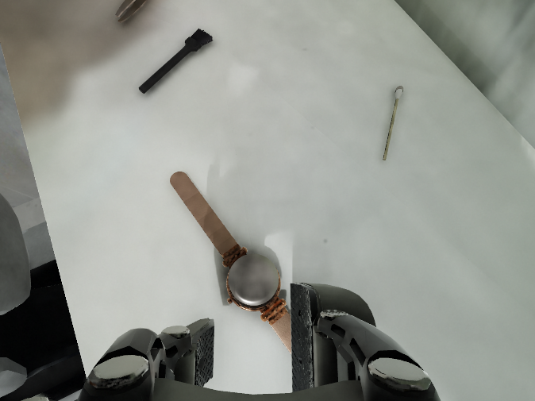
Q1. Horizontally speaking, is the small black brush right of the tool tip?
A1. No

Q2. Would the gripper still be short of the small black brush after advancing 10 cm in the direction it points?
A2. No

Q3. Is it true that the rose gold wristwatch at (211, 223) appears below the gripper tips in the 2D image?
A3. No.

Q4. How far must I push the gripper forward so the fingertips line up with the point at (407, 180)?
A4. Still 3.5 cm.

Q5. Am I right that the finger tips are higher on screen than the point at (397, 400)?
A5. Yes.

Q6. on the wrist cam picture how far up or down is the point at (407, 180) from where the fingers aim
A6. Just 9.1 cm up.

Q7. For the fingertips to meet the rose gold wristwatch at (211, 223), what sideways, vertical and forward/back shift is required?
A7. Roughly 2.6 cm to the left, 6.0 cm up and 2.8 cm forward.

